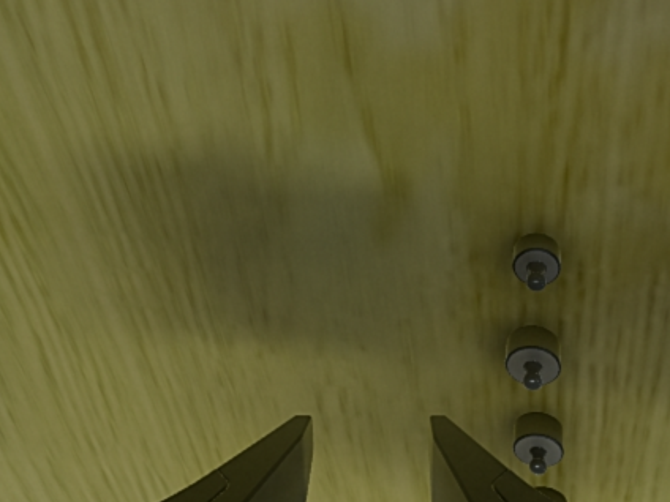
I'd like the distance from the camera to pixel (218, 403). (in centimetres) Reply in plain English. Pixel (218, 403) appears at a camera distance of 23.0 centimeters.
I want to know how far pixel (383, 97) is from the camera. (in centimetres) Reply in plain English. The image puts pixel (383, 97) at a depth of 14.5 centimeters.
Which has the lower depth value, pixel (438, 281) or pixel (585, 52)? Reply in plain English. Between pixel (585, 52) and pixel (438, 281), the nearer to the camera turns out to be pixel (585, 52).
Let me check the distance from pixel (438, 281) to pixel (383, 97). (in centimetres) Reply in plain English. Pixel (438, 281) and pixel (383, 97) sit about 5.5 centimeters from each other.
How far away does pixel (607, 108) sit from the point where this was shot in centimetres? Reply in plain English. Pixel (607, 108) sits 13.2 centimeters from the camera.
At what distance from the camera does pixel (334, 466) appear in centimetres? Reply in plain English. Pixel (334, 466) has a depth from the camera of 23.5 centimeters.
What is the depth value of pixel (168, 232) in centimetres? Reply in plain English. The image puts pixel (168, 232) at a depth of 18.9 centimeters.
